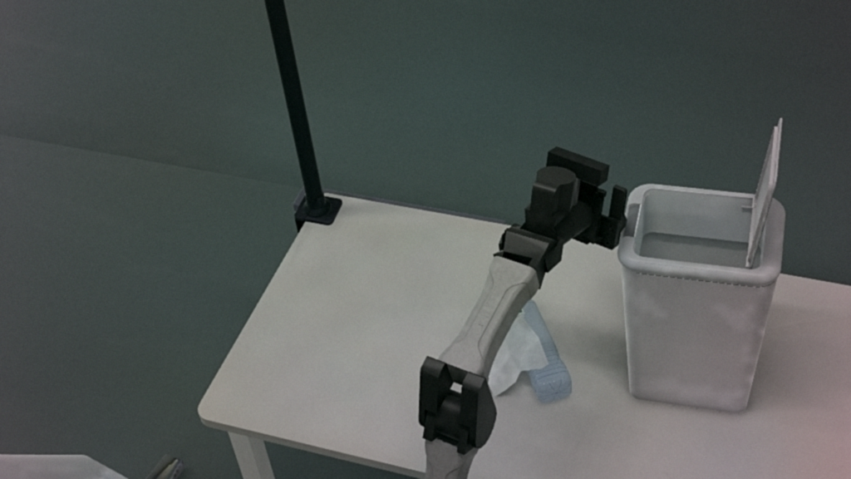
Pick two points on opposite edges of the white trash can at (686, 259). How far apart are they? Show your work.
Real size ~ 24.3 cm
Endpoints: (617, 254), (781, 267)
Size in the image = sqrt((781 - 617)**2 + (267 - 254)**2) = 165 px
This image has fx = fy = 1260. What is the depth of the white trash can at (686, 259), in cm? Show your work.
Distance from the camera = focal length * real size / size in the image = 1260 * 24.3 / 165 = 185.6 cm
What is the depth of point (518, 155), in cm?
379.3
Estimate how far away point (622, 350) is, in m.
2.25
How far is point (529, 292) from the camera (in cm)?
176.0
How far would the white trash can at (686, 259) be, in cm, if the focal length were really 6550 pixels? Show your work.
Distance from the camera = focal length * real size / size in the image = 6550 * 24.3 / 165 = 964.6 cm
